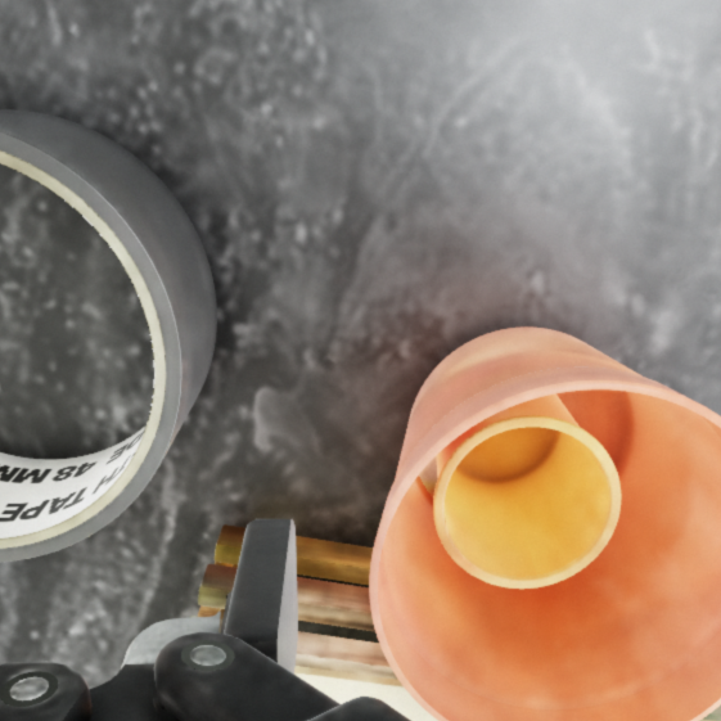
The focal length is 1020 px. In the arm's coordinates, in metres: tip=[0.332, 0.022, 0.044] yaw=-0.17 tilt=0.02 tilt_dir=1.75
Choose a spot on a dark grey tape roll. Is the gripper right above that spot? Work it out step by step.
Dark grey tape roll: pixel (3, 494)
Spot straight below the gripper: (499, 402)
Gap right in the picture ≈ -0.116 m
Gap up in the picture ≈ -0.018 m
Picture right, in the arm's axes = (cos(yaw), sin(yaw)) = (cos(-0.17), sin(-0.17)) = (0.986, -0.169)
Picture up, in the arm's axes = (-sin(yaw), cos(yaw)) = (0.169, 0.986)
Move = gap right × picture right + gap up × picture up = -0.116 × (0.986, -0.169) + (-0.018) × (0.169, 0.986) = (-0.117, 0.002) m
Goal = tip + move = (0.332, 0.022) + (-0.117, 0.002) = (0.215, 0.024) m
Distance to move = √((-0.117)² + 0.002²) = 0.117 m
Lined up (within 0.02 m)? 0.117 ≥ 0.02, so no
